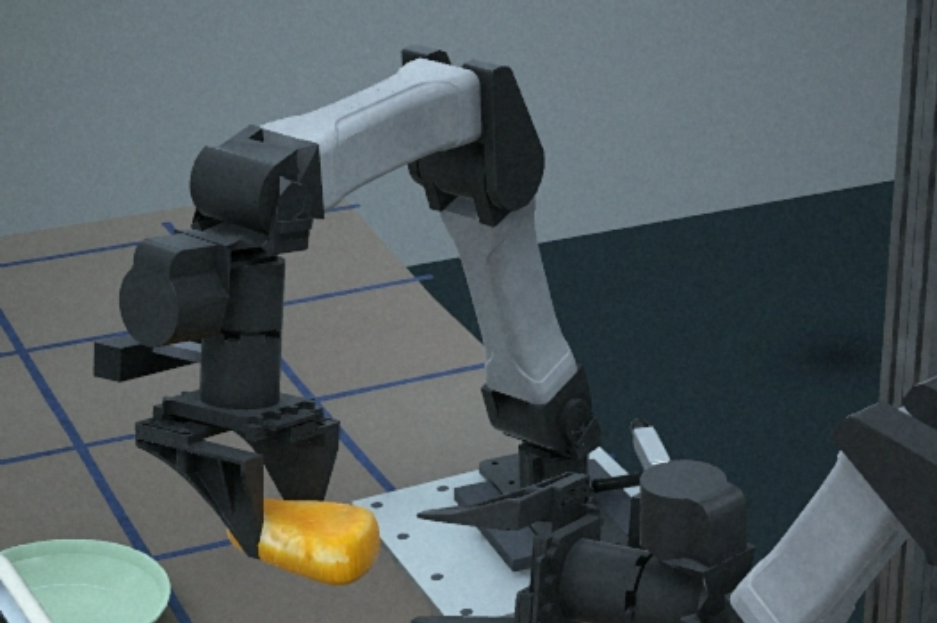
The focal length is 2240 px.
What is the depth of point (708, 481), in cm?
147.6
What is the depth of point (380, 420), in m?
2.213
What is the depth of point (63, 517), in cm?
204.3
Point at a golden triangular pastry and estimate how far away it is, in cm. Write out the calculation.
Location: (328, 533)
Edges: (262, 535), (379, 549)
Apparent size = sqrt((379 - 262)^2 + (549 - 535)^2) = 118 px
Physical size ≈ 8.3 cm
Distance = focal length * physical size / apparent size = 2240 * 8.3 / 118 = 157.6 cm
